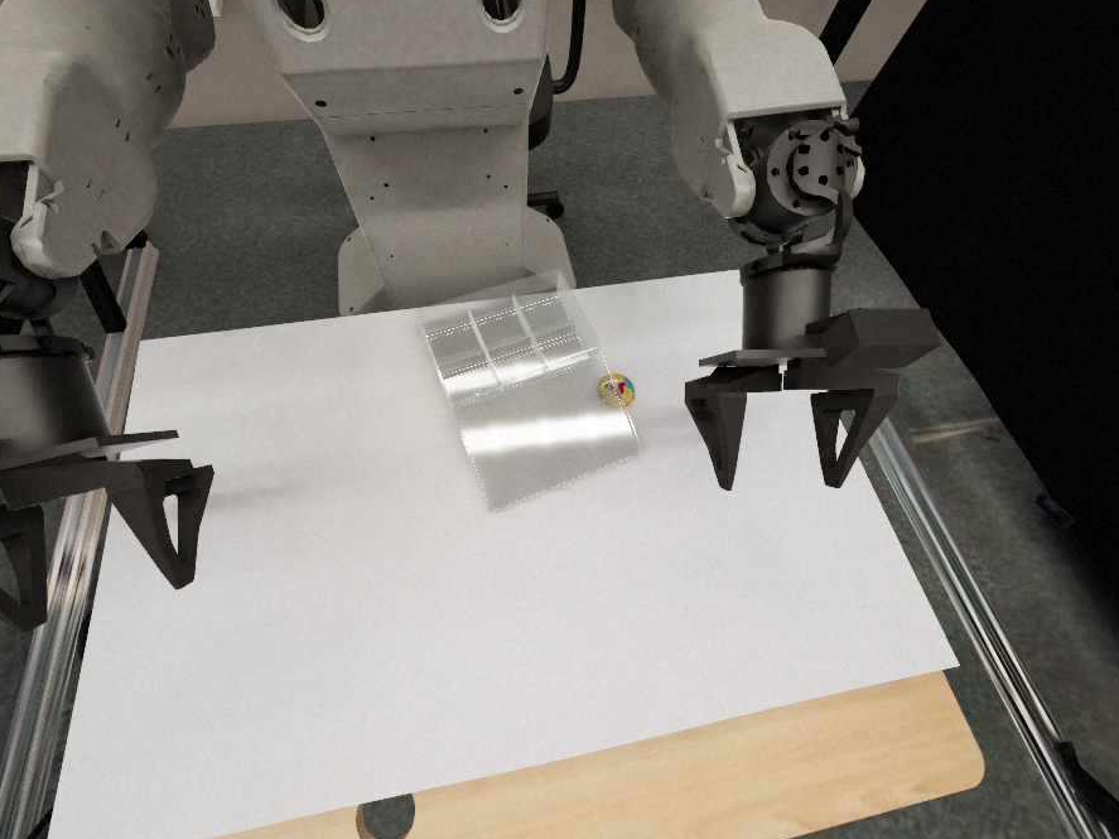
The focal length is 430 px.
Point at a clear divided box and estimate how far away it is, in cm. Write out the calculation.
Position in the image: (534, 419)
Opposite edges: (493, 286), (568, 486)
Span in the image = √((568 − 493)² + (486 − 286)²) = 214 px
Physical span ≈ 25.2 cm
Depth = focal length × physical span / span in the image = 430 × 25.2 / 214 = 50.6 cm
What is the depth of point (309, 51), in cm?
27.3
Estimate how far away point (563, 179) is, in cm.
154.1
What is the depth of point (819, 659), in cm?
40.8
